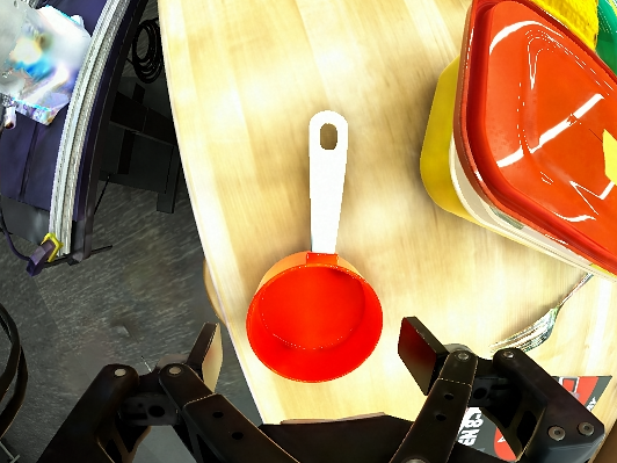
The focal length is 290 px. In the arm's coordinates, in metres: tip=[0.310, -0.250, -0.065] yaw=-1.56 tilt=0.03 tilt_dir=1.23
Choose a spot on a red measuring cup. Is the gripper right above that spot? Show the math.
Red measuring cup: at (338, 323)
Where the gripper would land: (308, 304)
Offset right in the image ≈ 0.019 m
Offset up in the image ≈ -0.013 m
Image right, in the arm's axes = (cos(yaw), sin(yaw)) = (cos(-1.56), sin(-1.56)) = (0.011, -1.000)
Image up, in the arm's axes = (-sin(yaw), cos(yaw)) = (1.000, 0.011)
Move = offset right × image right + offset up × image up = 0.019 × (0.011, -1.000) + (-0.013) × (1.000, 0.011) = (-0.013, -0.019) m
Target = tip + move = (0.310, -0.250) + (-0.013, -0.019) = (0.297, -0.269) m
Length of the move = √((-0.013)² + (-0.019)²) = 0.023 m
Lined up (within 0.02 m)? 0.023 ≥ 0.02, so no
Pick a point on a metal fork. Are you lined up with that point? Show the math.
Metal fork: at (552, 315)
Where the gripper would land: (308, 304)
Offset right in the image ≈ 0.207 m
Offset up in the image ≈ -0.029 m
Image right, in the arm's axes = (cos(yaw), sin(yaw)) = (cos(-1.56), sin(-1.56)) = (0.011, -1.000)
Image up, in the arm's axes = (-sin(yaw), cos(yaw)) = (1.000, 0.011)
Move = offset right × image right + offset up × image up = 0.207 × (0.011, -1.000) + (-0.029) × (1.000, 0.011) = (-0.027, -0.207) m
Target = tip + move = (0.310, -0.250) + (-0.027, -0.207) = (0.283, -0.457) m
Length of the move = √((-0.027)² + (-0.207)²) = 0.209 m
Lined up (within 0.02 m)? 0.209 ≥ 0.02, so no
